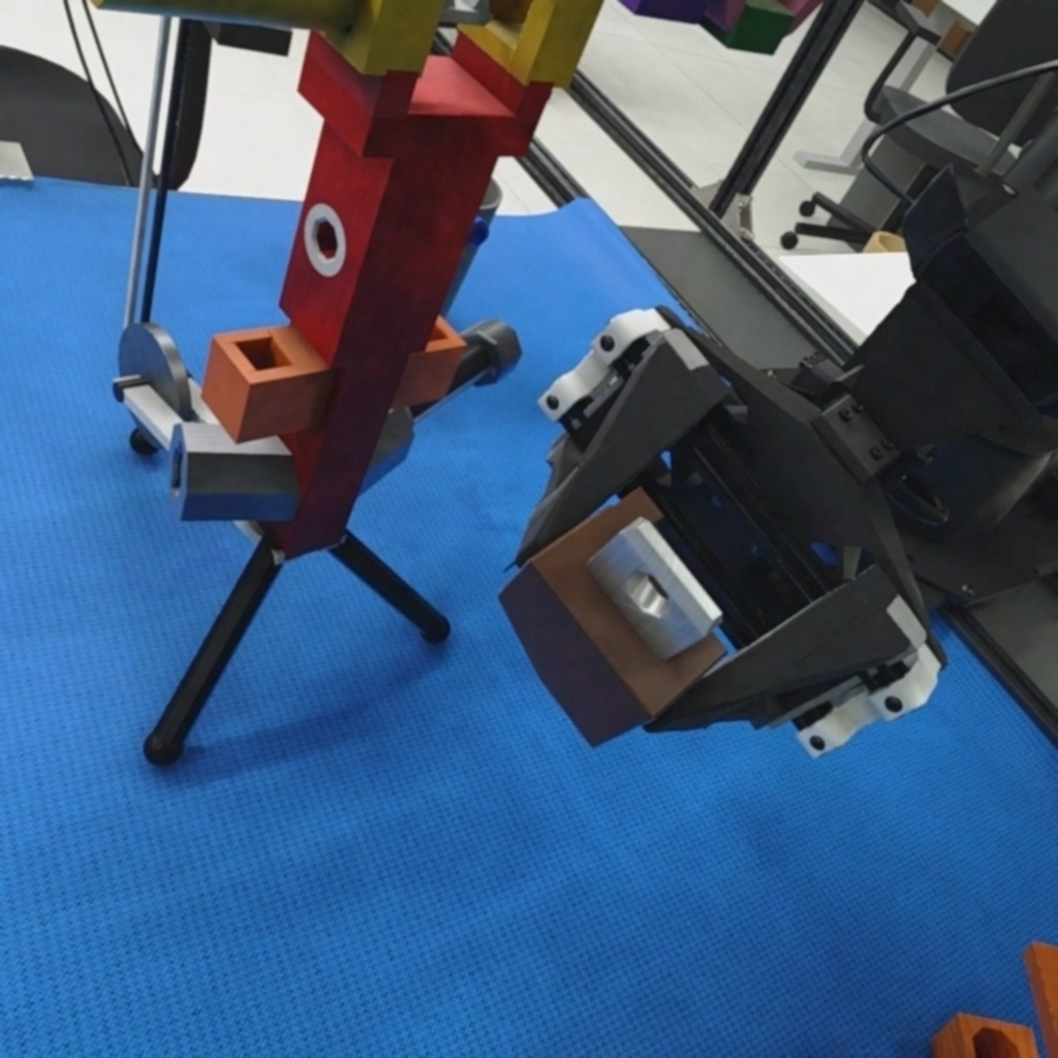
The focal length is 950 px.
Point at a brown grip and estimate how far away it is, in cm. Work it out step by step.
Position in the image: (658, 624)
Endpoints: (560, 537), (673, 701)
Span in pixels = sqrt((673 - 560)**2 + (701 - 537)**2) = 199 px
Physical span ~ 4.8 cm
Distance from the camera = focal length * physical span / span in pixels = 950 * 4.8 / 199 = 22.9 cm
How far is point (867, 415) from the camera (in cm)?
31.7
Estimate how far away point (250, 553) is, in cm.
41.3
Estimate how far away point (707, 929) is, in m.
0.373
